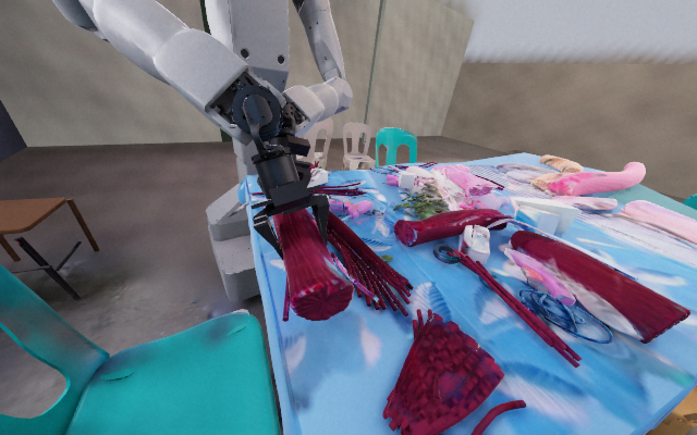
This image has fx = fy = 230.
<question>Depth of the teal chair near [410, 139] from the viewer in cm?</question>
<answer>Approximately 178.4 cm.</answer>
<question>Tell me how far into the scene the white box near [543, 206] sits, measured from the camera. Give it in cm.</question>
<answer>Approximately 65.2 cm.</answer>
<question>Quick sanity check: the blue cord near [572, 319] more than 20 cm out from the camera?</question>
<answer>Yes.</answer>
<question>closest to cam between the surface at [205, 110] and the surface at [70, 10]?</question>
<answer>The surface at [205, 110].</answer>
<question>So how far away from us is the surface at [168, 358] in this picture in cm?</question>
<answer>Approximately 57.7 cm.</answer>
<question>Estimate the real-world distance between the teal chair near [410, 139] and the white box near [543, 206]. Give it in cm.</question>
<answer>Approximately 127.1 cm.</answer>
